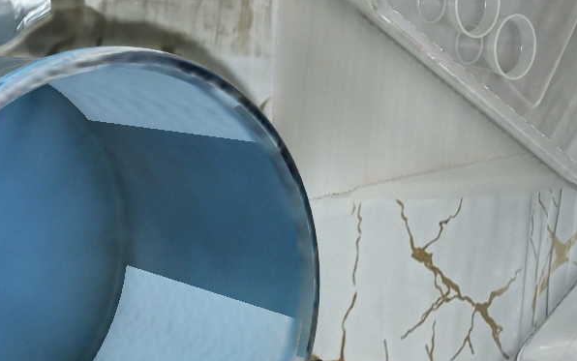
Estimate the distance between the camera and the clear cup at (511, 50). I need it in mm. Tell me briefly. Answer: 979 mm from the camera.
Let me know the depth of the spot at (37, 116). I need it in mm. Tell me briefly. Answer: The depth is 744 mm.
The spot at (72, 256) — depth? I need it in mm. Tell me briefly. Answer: It's roughly 771 mm from the lens.
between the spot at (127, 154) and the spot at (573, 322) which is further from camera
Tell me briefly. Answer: Farther: the spot at (573, 322)
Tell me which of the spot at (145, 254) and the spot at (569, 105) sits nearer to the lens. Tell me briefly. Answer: The spot at (145, 254) is closer.
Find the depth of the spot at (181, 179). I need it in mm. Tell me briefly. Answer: The depth is 733 mm.
